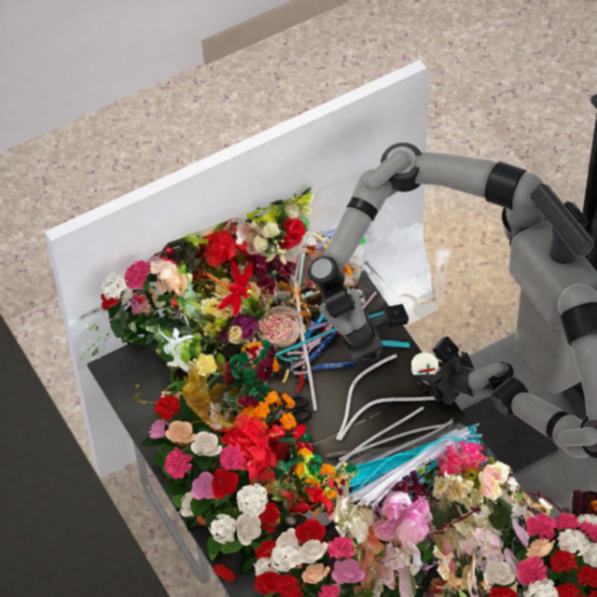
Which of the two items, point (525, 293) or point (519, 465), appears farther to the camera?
point (519, 465)

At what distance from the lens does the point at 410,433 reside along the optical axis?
440.3cm

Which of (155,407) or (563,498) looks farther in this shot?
(563,498)

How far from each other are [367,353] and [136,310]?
504 millimetres

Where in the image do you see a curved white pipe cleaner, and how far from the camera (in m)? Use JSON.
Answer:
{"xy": [356, 379], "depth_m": 4.483}

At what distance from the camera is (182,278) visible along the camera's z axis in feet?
14.32

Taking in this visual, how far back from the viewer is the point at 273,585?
4.08 meters

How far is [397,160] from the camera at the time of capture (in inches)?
168.80

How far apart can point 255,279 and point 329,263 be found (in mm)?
289

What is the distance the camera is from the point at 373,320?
431.3 centimetres

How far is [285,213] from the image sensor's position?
447.8 cm

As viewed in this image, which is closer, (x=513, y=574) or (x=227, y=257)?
(x=513, y=574)

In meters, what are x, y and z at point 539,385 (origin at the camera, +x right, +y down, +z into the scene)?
(0.558, 0.202, 4.816)

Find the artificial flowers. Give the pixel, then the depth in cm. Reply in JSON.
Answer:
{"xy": [185, 276], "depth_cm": 436.6}

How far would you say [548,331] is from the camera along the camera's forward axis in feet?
14.42

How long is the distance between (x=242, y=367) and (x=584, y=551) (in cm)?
83.0

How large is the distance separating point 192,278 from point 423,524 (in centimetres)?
77.2

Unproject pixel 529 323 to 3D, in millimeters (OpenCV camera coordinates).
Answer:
(496, 53, 4470)

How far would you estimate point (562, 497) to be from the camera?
15.246ft
